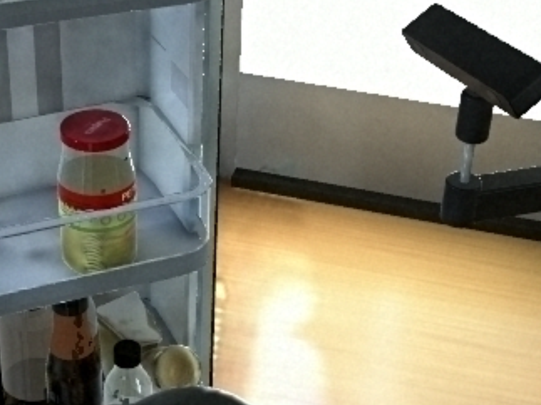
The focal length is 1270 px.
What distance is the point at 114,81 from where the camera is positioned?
136.5cm

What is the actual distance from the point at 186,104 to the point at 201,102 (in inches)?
0.65

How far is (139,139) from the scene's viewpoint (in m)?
1.415

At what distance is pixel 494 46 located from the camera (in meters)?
1.054

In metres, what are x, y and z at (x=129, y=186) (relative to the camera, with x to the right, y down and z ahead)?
(-0.135, -0.015, 1.210)

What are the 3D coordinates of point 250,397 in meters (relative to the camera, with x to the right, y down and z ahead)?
(-0.046, 0.448, 2.901)

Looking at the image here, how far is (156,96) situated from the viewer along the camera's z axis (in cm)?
136.8

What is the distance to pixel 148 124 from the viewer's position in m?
1.386

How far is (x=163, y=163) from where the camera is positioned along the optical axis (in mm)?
1366

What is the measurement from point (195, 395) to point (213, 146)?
2.224 feet

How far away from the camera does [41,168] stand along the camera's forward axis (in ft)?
4.507

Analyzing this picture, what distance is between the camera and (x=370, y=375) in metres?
2.989

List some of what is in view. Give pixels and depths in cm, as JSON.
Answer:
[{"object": "pickle jar", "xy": [92, 174], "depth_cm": 118.4}, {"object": "sauce bottle", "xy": [77, 377], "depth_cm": 130.6}]
